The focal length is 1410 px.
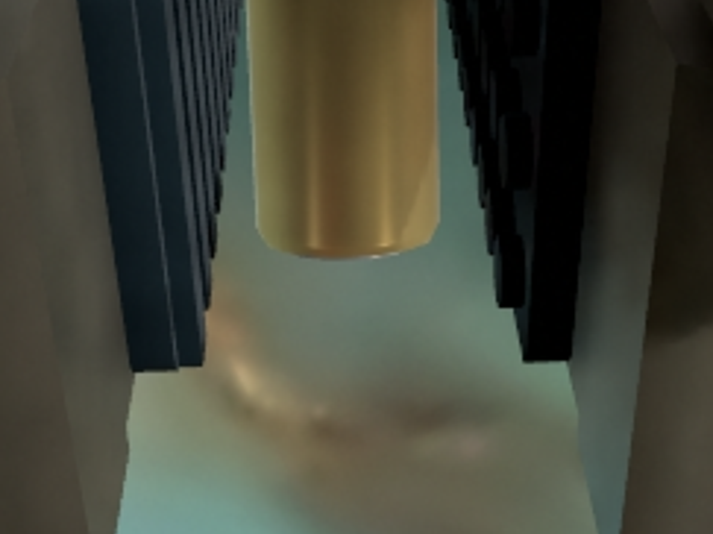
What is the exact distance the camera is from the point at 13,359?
4.5 cm

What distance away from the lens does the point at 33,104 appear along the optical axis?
43mm

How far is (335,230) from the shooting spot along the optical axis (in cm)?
10.1

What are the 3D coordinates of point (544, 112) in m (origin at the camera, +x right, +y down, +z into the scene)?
(0.007, -0.006, 0.054)

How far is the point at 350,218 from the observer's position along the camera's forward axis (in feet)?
0.329

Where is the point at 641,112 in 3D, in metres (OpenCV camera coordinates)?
(0.009, -0.005, 0.045)

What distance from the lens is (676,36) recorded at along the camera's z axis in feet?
0.135

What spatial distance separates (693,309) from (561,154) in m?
0.012

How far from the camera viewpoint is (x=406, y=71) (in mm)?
99

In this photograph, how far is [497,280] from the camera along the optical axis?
2.42 inches

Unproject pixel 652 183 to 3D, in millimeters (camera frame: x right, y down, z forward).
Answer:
(9, -3, 43)

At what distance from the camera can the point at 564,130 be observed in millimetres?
54

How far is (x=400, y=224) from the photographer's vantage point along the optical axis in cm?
10.2
